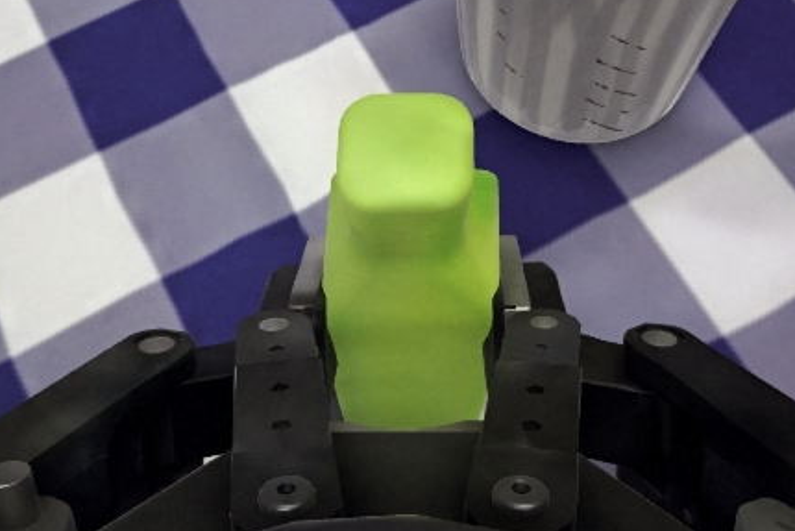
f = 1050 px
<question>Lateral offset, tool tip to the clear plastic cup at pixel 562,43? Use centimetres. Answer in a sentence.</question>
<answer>The horizontal offset in the image from the tool tip to the clear plastic cup at pixel 562,43 is 3.4cm to the right.</answer>
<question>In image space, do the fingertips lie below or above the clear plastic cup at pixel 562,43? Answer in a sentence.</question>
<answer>The fingertips appear below the clear plastic cup at pixel 562,43 in the shot.</answer>
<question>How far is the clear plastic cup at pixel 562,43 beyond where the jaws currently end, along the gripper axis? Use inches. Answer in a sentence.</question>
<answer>Counting only the direction the gripper points, the clear plastic cup at pixel 562,43 is ahead of the jaw tips by 1.5in.</answer>
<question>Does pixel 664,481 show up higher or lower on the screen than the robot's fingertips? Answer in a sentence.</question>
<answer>Pixel 664,481 is lower in the 2D image.</answer>
